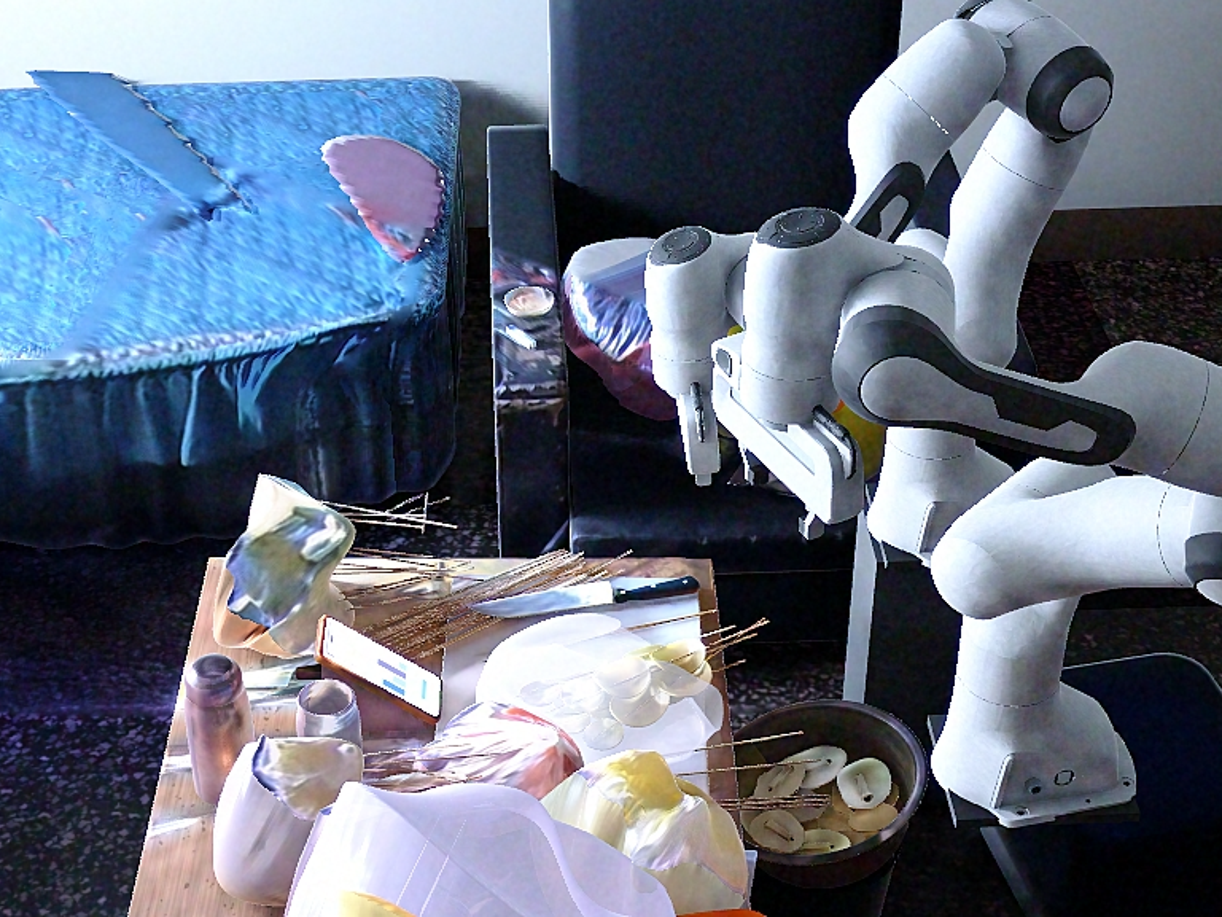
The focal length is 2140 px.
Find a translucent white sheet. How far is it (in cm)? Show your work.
Location: (589, 685)
Opposite edges: (509, 638), (696, 748)
Apparent size = √((696 − 509)² + (748 − 638)²) = 217 px
Actual size ≈ 26.0 cm
Depth = focal length × actual size ÷ apparent size = 2140 × 26.0 ÷ 217 = 256.4 cm
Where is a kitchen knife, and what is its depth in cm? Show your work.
Location: (535, 599)
Opposite edges: (477, 612), (612, 591)
Apparent size = √((612 − 477)² + (612 − 591)²) = 137 px
Actual size ≈ 17.2 cm
Depth = focal length × actual size ÷ apparent size = 2140 × 17.2 ÷ 137 = 268.7 cm
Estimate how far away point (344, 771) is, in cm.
224.0
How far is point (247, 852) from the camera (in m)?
2.22
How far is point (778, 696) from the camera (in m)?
3.18
